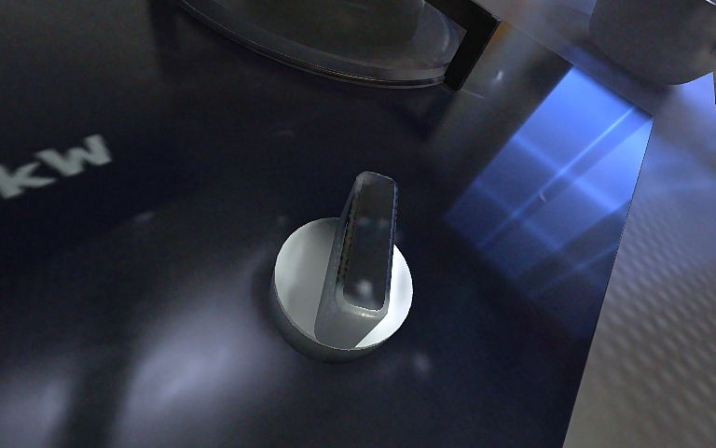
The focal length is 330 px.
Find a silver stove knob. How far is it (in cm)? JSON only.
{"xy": [345, 299], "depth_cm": 5.9}
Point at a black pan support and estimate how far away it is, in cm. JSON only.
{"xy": [479, 29], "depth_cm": 16.5}
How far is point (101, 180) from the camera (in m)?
0.096
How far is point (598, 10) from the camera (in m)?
0.346
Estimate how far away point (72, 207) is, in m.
0.089
